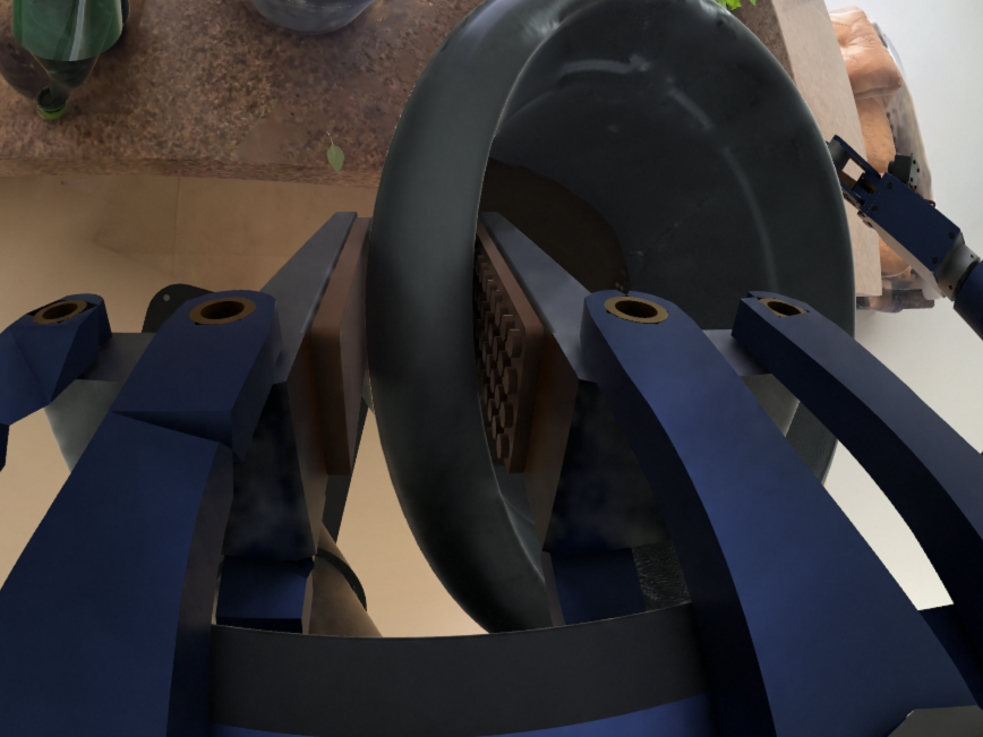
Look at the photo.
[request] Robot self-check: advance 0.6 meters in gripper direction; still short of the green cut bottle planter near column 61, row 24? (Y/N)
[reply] N
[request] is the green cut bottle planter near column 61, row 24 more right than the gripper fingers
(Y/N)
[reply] N
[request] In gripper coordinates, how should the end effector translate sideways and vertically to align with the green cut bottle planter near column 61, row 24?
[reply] left by 0.268 meters, up by 0.127 meters
